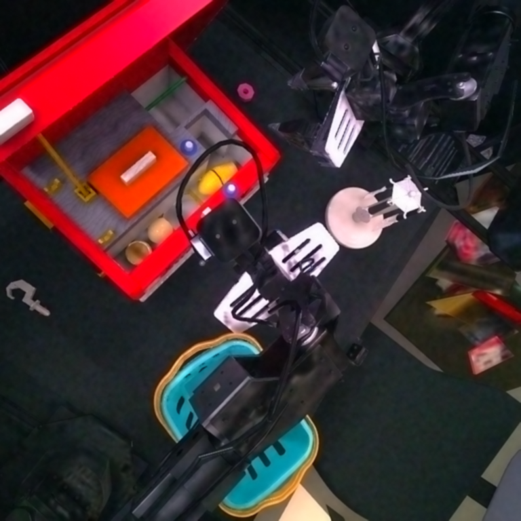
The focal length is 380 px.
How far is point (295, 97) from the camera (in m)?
0.846
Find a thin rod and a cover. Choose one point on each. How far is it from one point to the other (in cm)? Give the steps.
Thin rod: at (46, 144), depth ≈ 39.7 cm
Cover: at (114, 180), depth ≈ 53.3 cm
Difference in the image plane ≈ 2.1 cm
Depth difference = 53.3 - 39.7 = 13.6 cm
Distance = √(difference in the image plane² + depth difference²) = √(2.1² + 13.6²) = 13.8 cm
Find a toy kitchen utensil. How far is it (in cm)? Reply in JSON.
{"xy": [368, 211], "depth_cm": 71.5}
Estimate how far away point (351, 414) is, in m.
0.999
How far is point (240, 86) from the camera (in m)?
0.803
